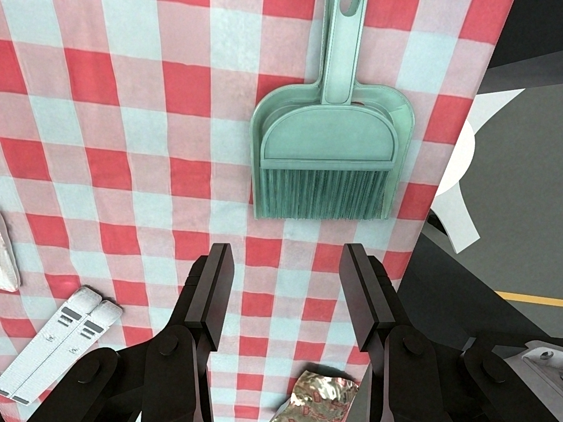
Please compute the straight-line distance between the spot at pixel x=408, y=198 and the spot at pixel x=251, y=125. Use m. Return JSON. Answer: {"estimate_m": 0.18}
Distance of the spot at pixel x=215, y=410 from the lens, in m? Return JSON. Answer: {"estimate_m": 0.38}
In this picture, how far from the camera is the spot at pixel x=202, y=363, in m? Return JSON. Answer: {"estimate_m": 0.07}
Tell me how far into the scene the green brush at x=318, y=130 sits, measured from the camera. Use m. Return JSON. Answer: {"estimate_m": 0.18}
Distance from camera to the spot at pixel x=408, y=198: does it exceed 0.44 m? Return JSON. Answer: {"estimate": false}
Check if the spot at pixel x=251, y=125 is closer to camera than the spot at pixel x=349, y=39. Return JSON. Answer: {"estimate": false}
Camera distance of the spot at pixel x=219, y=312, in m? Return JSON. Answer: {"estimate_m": 0.08}
